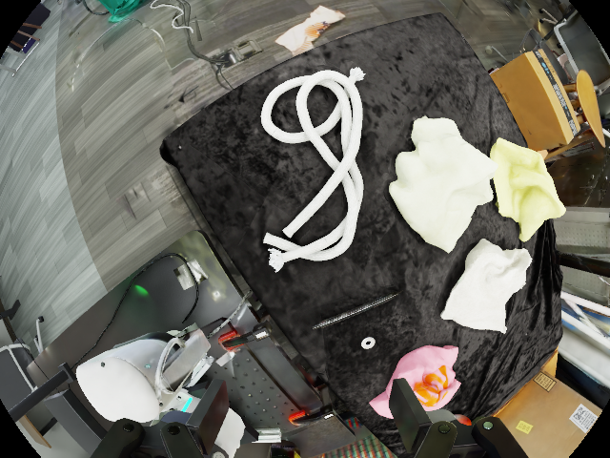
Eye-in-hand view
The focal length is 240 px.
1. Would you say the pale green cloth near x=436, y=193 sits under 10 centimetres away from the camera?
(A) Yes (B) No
B
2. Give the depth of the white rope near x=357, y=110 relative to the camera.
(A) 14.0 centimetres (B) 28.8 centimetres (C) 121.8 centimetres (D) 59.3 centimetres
B
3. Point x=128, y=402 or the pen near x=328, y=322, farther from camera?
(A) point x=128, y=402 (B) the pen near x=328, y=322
B
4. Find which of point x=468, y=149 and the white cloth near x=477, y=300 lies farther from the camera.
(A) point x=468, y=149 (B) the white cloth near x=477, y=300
B
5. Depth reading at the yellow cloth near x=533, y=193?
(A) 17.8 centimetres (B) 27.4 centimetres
B
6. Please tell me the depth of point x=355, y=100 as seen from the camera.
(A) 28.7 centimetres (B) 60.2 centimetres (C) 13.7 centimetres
A
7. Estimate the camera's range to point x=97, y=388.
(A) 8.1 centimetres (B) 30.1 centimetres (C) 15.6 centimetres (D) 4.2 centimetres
C
